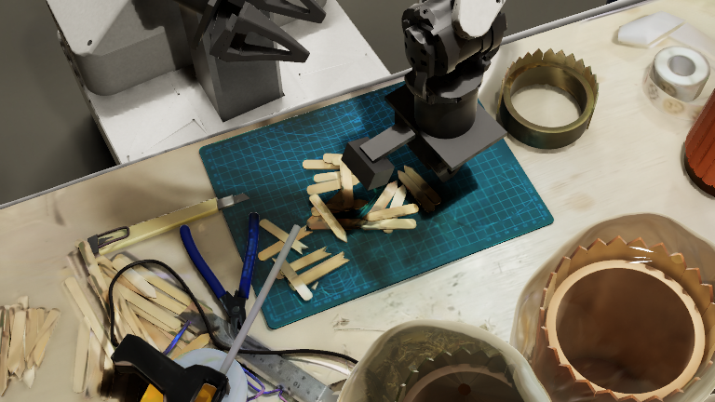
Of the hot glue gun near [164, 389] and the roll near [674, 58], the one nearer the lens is the hot glue gun.
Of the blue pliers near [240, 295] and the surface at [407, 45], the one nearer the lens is the surface at [407, 45].
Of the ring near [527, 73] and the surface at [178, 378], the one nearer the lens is the surface at [178, 378].
